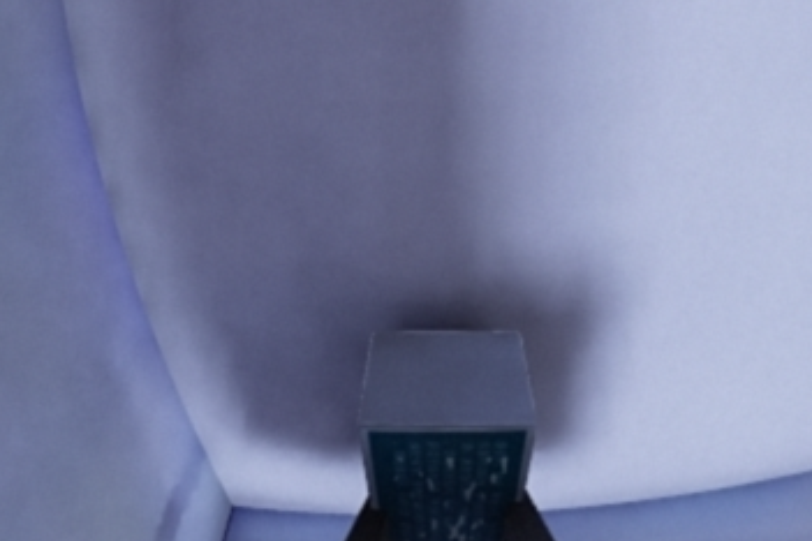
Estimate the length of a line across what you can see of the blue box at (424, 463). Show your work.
Physical size ≈ 3.1 cm
Edge pixels: (363, 463), (529, 463)
Size in pixels = 529 - 363 = 166 px
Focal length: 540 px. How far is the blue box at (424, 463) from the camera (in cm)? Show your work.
Distance from the camera = focal length · physical size / size in pixels = 540 · 3.1 / 166 = 10.1 cm
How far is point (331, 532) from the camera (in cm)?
16.9
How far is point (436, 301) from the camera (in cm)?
12.7
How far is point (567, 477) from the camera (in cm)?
16.3
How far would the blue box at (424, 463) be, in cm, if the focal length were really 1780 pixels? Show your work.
Distance from the camera = focal length · physical size / size in pixels = 1780 · 3.1 / 166 = 33.2 cm
